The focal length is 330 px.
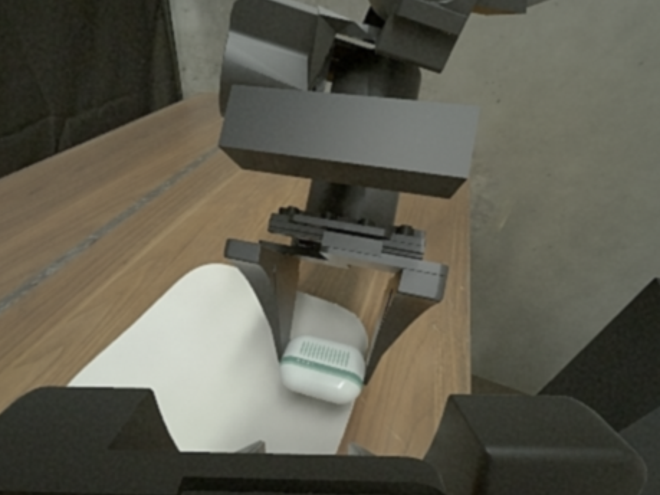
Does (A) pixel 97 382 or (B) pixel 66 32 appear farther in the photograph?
(B) pixel 66 32

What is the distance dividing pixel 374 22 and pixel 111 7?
0.736 metres

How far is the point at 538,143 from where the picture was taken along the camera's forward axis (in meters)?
0.801

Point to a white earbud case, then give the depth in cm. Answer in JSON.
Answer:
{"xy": [332, 371], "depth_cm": 22.7}

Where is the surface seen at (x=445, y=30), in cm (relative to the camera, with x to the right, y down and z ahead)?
(5.1, -9.9, 15.8)

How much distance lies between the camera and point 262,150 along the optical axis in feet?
0.400

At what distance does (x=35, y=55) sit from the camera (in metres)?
0.530

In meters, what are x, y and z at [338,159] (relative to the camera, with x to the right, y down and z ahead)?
(0.002, -0.031, 0.118)

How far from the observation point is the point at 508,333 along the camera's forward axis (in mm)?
1146

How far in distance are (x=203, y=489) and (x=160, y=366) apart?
0.960ft

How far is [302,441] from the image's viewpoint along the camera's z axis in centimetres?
24.5

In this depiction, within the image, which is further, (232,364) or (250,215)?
(250,215)

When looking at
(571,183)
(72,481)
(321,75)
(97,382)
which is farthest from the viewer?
(571,183)

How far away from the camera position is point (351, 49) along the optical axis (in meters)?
0.202

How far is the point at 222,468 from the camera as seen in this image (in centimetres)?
3.6

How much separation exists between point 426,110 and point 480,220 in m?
0.911

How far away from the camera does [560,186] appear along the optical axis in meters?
0.841

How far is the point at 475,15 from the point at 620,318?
2.003 feet
